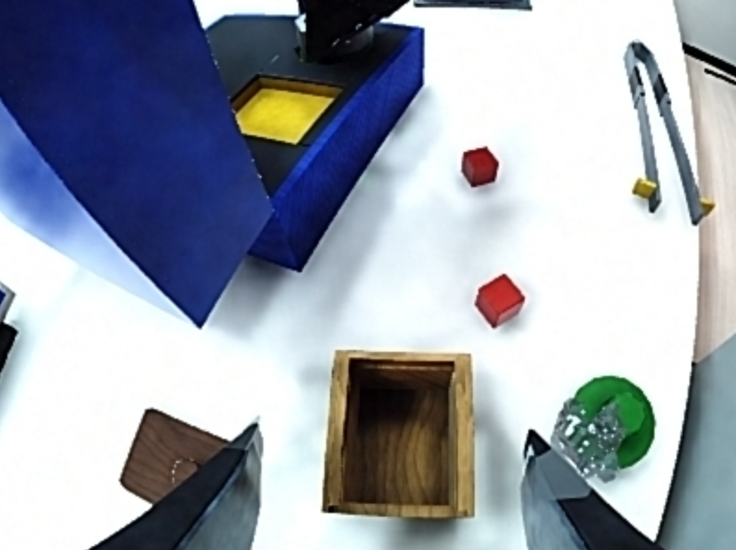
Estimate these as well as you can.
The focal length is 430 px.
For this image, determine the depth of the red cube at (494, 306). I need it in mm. around 173 mm
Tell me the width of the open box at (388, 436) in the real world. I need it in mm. around 46 mm
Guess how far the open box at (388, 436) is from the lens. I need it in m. around 0.156 m
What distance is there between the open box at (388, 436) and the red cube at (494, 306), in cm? around 6.6 cm
